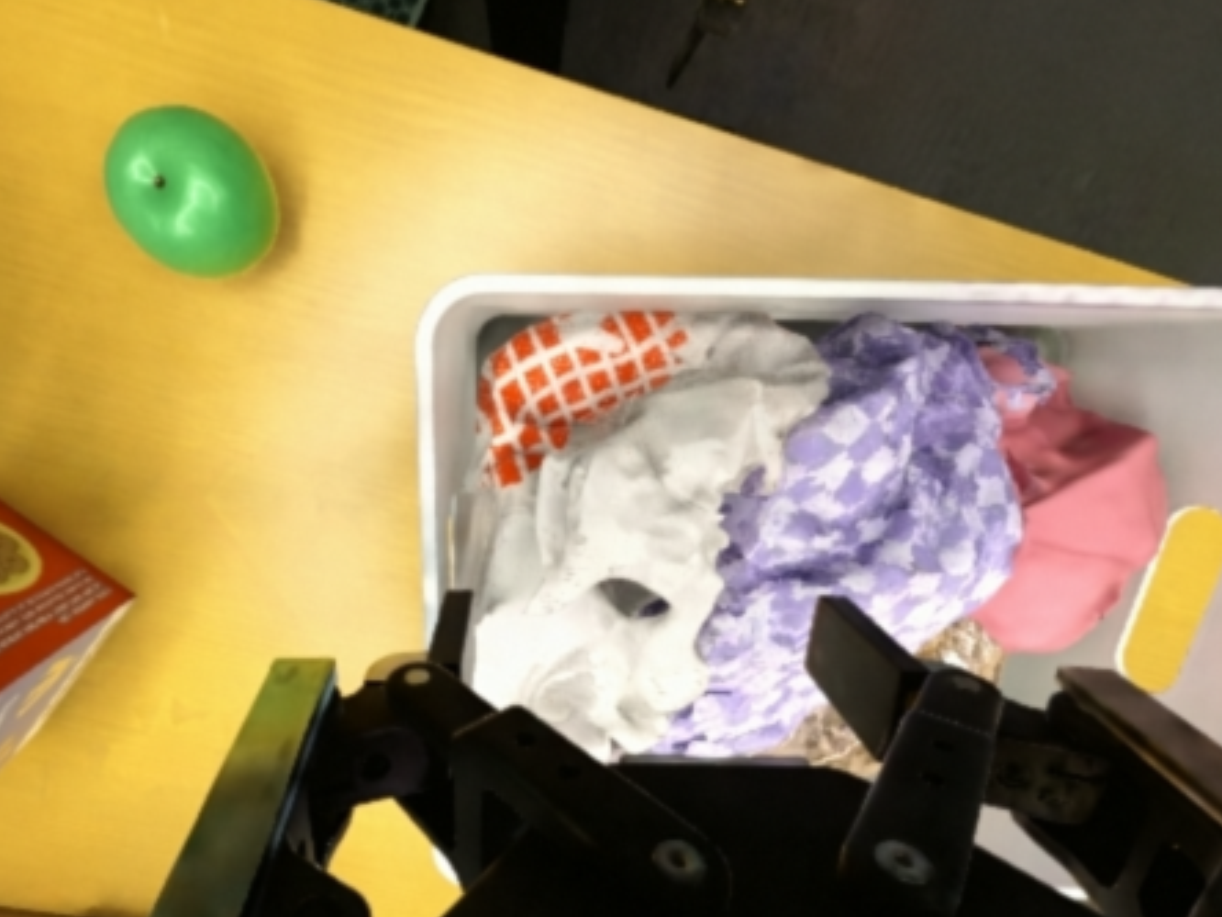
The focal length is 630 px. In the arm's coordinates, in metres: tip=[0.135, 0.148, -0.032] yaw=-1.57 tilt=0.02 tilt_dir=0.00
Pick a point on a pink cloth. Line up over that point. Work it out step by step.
Pink cloth: at (1072, 455)
Going straight down, the gripper lands at: (612, 544)
Error right in the picture ~ 0.257 m
Error up in the picture ~ 0.011 m
Picture right, in the arm's axes = (cos(yaw), sin(yaw)) = (cos(-1.57), sin(-1.57)) = (0.001, -1.000)
Picture up, in the arm's axes = (-sin(yaw), cos(yaw)) = (1.000, 0.001)
Move = error right * picture right + error up * picture up = 0.257 * (0.001, -1.000) + 0.011 * (1.000, 0.001) = (0.011, -0.257) m
New position = tip + move = (0.135, 0.148) + (0.011, -0.257) = (0.146, -0.109) m
Length of the move = sqrt(0.011**2 + (-0.257)**2) = 0.257 m
Lined up already (within 0.02 m)? 0.257 >= 0.02, so no
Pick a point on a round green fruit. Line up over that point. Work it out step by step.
Round green fruit: at (180, 221)
Going straight down, the gripper lands at: (612, 544)
Error right in the picture ~ -0.196 m
Error up in the picture ~ 0.114 m
Picture right, in the arm's axes = (cos(yaw), sin(yaw)) = (cos(-1.57), sin(-1.57)) = (0.001, -1.000)
Picture up, in the arm's axes = (-sin(yaw), cos(yaw)) = (1.000, 0.001)
Move = error right * picture right + error up * picture up = -0.196 * (0.001, -1.000) + 0.114 * (1.000, 0.001) = (0.114, 0.196) m
New position = tip + move = (0.135, 0.148) + (0.114, 0.196) = (0.249, 0.344) m
Length of the move = sqrt(0.114**2 + 0.196**2) = 0.227 m
Lined up already (within 0.02 m)? 0.227 >= 0.02, so no
